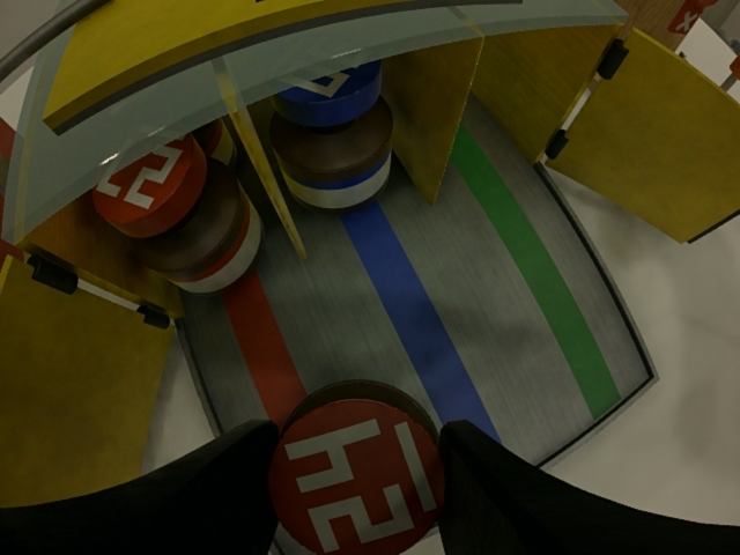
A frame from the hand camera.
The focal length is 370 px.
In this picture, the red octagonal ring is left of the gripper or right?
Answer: Right.
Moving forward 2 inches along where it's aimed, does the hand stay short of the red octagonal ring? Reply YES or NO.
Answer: NO.
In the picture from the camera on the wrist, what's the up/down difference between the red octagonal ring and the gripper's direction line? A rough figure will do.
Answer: 7 inches up.
